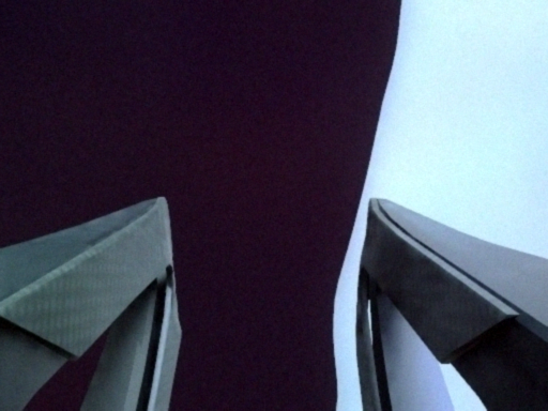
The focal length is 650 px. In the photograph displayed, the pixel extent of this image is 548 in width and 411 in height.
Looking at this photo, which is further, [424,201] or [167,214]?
[424,201]

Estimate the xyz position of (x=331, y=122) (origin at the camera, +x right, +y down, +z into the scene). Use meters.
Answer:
(0.018, -0.026, 0.202)

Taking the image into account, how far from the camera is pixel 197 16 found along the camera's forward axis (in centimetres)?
19.3

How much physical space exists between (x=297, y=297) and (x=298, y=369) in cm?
2.3

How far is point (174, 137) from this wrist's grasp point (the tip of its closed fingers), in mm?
95

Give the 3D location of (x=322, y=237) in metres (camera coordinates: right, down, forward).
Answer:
(0.015, 0.010, 0.203)

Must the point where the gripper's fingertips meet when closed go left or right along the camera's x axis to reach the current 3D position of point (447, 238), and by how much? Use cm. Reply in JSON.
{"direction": "right", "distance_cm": 2.1}

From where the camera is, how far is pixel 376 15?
0.20m

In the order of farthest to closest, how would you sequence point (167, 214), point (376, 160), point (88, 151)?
point (376, 160) → point (88, 151) → point (167, 214)

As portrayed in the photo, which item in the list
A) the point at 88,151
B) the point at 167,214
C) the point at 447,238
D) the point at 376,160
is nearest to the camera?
the point at 447,238

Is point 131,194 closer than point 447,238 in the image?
No

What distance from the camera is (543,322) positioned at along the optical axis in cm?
4.3

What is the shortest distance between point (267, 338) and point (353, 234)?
43 mm

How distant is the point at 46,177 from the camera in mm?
186

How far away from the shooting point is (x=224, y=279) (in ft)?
0.65

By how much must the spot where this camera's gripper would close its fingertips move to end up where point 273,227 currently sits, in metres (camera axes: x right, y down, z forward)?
(0.001, 0.002, 0.095)

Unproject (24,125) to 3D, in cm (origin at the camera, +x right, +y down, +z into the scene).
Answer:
(-7.1, -2.3, 18.4)

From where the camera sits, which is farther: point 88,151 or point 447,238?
point 88,151

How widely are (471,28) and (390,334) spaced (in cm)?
15.0

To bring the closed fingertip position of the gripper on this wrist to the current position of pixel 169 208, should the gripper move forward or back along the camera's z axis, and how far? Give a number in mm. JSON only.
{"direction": "forward", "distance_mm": 88}

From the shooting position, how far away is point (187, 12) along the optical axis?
192 mm

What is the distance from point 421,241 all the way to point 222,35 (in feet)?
0.45

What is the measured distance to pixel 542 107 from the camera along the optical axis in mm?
219

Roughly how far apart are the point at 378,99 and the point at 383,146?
1.5 centimetres

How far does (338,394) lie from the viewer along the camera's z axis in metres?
0.21

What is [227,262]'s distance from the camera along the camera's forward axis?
7.78 inches
